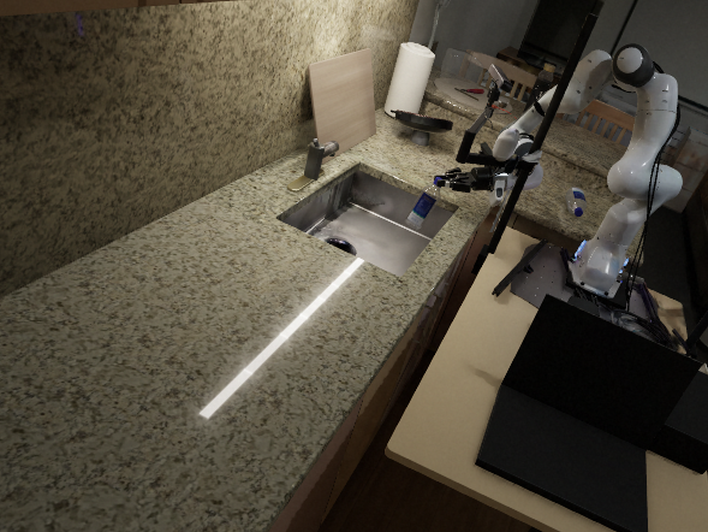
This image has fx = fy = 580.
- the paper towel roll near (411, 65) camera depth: 2.39 m
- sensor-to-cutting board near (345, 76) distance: 2.05 m
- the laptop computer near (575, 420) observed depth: 1.24 m
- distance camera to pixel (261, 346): 1.19 m
